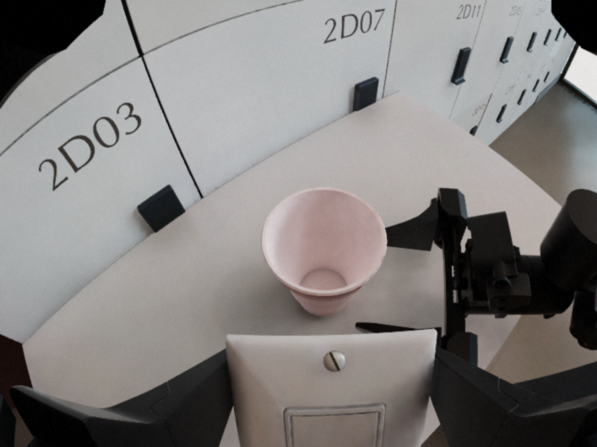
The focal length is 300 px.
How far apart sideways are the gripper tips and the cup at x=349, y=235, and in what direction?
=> Approximately 2.2 cm to the right.
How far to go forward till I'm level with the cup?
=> I'd say 17.7 cm.
